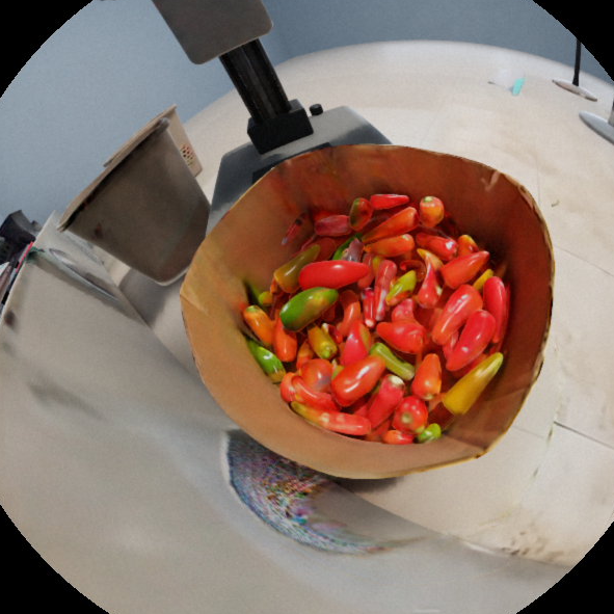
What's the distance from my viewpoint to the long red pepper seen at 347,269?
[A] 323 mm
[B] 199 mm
[A]

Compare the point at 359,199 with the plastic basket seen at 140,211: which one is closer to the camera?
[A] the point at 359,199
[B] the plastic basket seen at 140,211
[A]

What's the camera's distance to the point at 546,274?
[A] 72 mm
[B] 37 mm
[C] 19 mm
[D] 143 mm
[D]

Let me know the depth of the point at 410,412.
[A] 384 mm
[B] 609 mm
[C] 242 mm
[C]

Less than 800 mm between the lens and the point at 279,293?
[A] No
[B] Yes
[B]

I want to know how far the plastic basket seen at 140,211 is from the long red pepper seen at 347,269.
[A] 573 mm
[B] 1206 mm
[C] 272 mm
[A]

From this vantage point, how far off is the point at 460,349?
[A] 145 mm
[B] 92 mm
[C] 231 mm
[C]

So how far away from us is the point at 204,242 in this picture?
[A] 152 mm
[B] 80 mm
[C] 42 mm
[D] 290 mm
[D]

